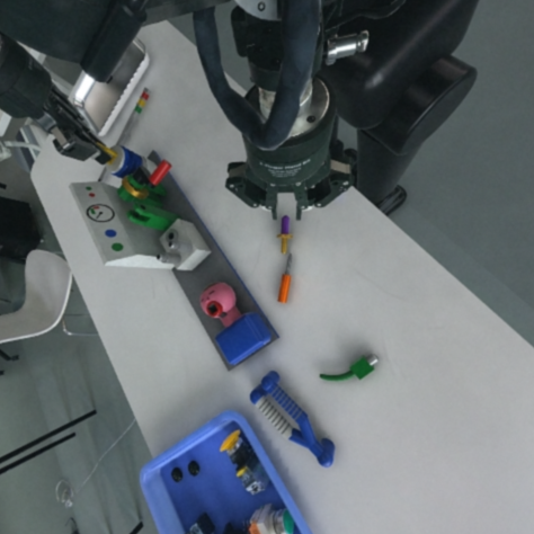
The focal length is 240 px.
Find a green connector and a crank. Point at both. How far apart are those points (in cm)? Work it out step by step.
Green connector: at (363, 363), depth ≈ 30.9 cm
Crank: at (141, 178), depth ≈ 41.6 cm
Offset across the image ≈ 42.5 cm
Depth offset = 41.6 − 30.9 = 10.7 cm
Straight-line distance = √(offset across the image² + depth offset²) = √(42.5² + 10.7²) = 43.8 cm
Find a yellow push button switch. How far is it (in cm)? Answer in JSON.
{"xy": [234, 445], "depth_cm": 36.8}
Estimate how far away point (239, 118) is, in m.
0.136
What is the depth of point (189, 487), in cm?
44.0
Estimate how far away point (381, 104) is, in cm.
32.5
